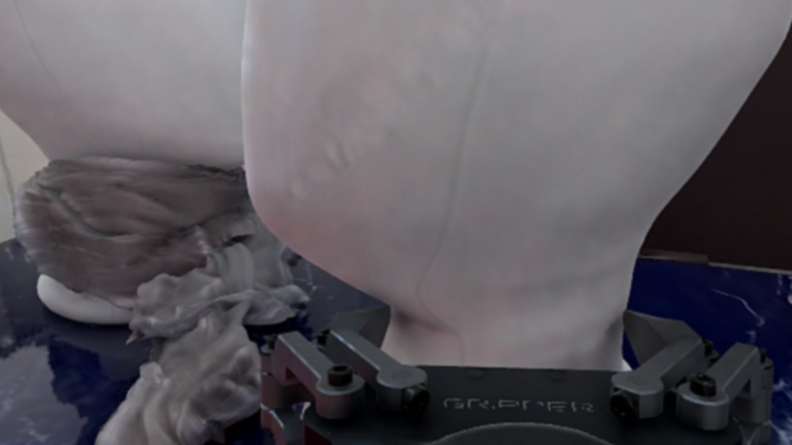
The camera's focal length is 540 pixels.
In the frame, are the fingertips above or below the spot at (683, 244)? In the frame, the fingertips are below the spot at (683, 244).
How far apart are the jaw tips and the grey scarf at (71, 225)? The separation between the fingertips and the grey scarf at (71, 225) measures 11.0 in.
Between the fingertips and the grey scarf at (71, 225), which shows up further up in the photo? In the photo, the grey scarf at (71, 225) appears further up.
